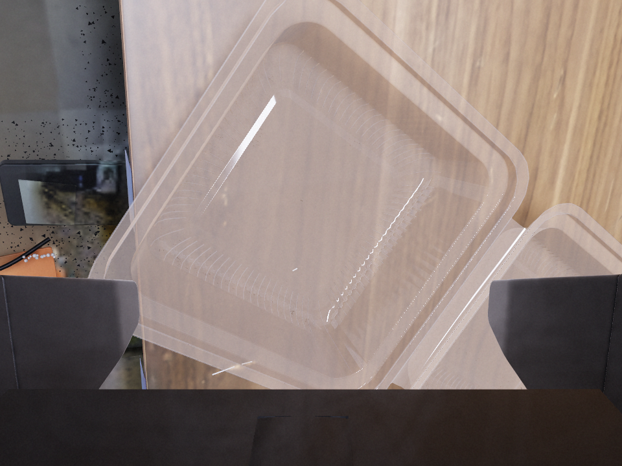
In camera coordinates, the surface at (153, 123) has a depth of 23.0 cm.
Relative to the camera, the surface at (538, 378) sits at a depth of 11.9 cm.
The distance between the lens and the surface at (402, 2) is 24.9 cm.
The distance between the lens and the surface at (98, 122) is 104.9 cm.
The camera is separated from the surface at (183, 70) by 22.7 cm.
